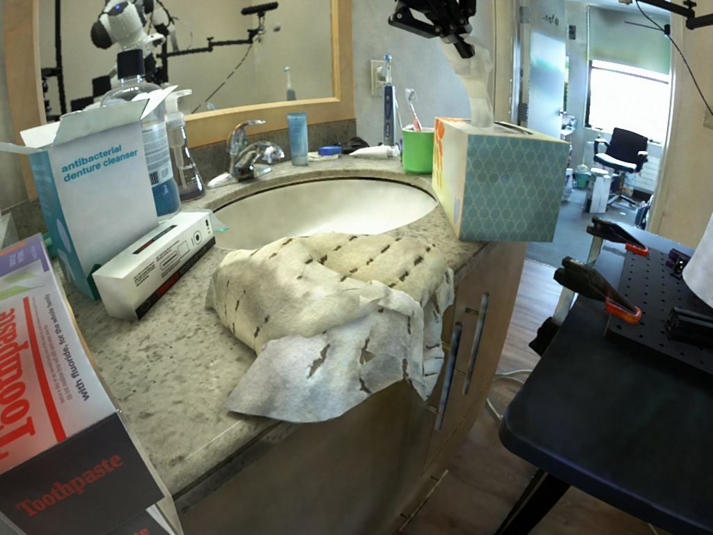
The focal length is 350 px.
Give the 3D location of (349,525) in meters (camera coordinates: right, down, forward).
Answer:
(-0.010, 0.370, 0.416)

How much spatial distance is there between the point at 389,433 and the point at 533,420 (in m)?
0.226

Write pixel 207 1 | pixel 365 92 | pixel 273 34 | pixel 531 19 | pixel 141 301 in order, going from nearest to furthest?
pixel 141 301 < pixel 207 1 < pixel 273 34 < pixel 365 92 < pixel 531 19

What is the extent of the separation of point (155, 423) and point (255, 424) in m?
0.062

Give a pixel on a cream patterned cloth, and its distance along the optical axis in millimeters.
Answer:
(322, 313), 186 millimeters

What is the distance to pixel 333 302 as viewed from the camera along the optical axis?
188mm

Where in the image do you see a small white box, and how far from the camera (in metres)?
[179, 251], 0.320 metres

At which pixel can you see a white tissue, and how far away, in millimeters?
[479, 95], 436 millimeters

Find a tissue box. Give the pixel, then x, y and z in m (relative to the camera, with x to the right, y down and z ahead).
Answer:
(521, 203), at (0.181, -0.071, 0.357)

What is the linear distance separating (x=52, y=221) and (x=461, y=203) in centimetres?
43.5

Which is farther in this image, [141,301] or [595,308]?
[595,308]

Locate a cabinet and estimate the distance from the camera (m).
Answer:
(422,483), 0.707 m

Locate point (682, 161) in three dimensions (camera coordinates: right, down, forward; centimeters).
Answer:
(164.4, -53.2, 119.4)

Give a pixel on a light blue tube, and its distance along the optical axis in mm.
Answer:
(295, 134), 727 mm

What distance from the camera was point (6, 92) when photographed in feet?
1.034

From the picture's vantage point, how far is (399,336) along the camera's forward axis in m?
0.203

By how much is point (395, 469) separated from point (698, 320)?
45.3 cm

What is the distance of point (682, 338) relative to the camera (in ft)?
0.784

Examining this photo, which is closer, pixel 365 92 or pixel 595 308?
pixel 595 308

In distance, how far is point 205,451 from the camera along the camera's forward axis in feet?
0.522

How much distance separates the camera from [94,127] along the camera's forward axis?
23.4 centimetres

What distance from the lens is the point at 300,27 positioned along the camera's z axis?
2.364ft

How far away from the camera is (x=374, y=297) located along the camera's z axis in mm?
195
